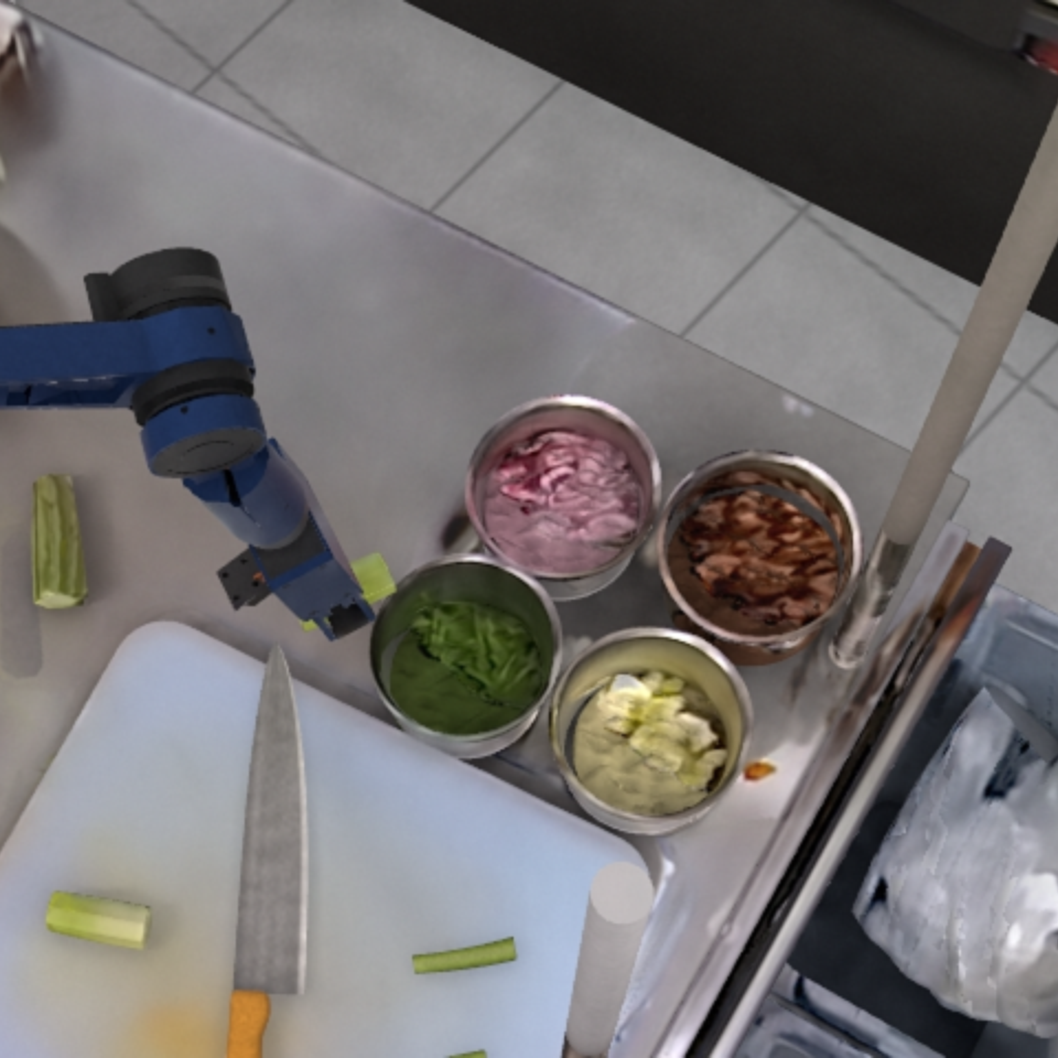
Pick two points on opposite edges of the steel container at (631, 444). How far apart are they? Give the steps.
True size ≈ 12.8 cm
Opposite edges: (484, 434), (641, 542)
Apparent size = √((641 - 484)² + (542 - 434)²) = 191 px
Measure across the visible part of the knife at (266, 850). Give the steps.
True size ≈ 4.3 cm
Opposite edges: (242, 849), (308, 854)
Apparent size = √((308 - 242)² + (854 - 849)²) = 66 px
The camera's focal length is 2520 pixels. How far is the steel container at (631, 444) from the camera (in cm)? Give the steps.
Depth = focal length × true size / apparent size = 2520 × 12.8 / 191 = 168.9 cm
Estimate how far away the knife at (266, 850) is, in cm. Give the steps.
Depth = focal length × true size / apparent size = 2520 × 4.3 / 66 = 164.2 cm
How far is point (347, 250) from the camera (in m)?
1.833
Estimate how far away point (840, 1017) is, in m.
1.937
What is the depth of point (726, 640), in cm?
165.1
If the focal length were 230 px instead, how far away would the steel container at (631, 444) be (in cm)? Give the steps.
Depth = focal length × true size / apparent size = 230 × 12.8 / 191 = 15.4 cm
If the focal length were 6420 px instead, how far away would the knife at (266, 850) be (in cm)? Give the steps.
Depth = focal length × true size / apparent size = 6420 × 4.3 / 66 = 418.3 cm
